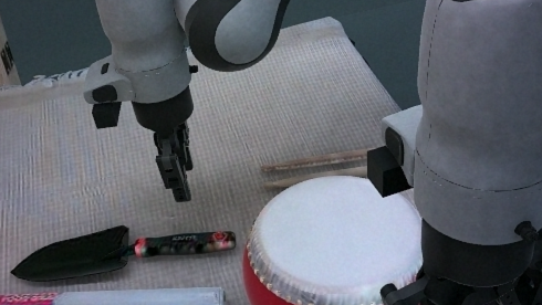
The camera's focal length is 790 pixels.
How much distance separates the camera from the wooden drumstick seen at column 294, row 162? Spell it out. one thousand two hundred thirty-eight millimetres
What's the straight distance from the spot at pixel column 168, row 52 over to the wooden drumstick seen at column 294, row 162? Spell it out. three hundred eighty-one millimetres
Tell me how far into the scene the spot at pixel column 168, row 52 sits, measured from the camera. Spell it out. nine hundred seventeen millimetres
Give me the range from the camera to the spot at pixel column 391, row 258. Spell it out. nine hundred nine millimetres
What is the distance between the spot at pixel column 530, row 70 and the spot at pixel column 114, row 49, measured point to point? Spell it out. six hundred millimetres
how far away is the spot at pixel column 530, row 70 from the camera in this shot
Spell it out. four hundred seventeen millimetres
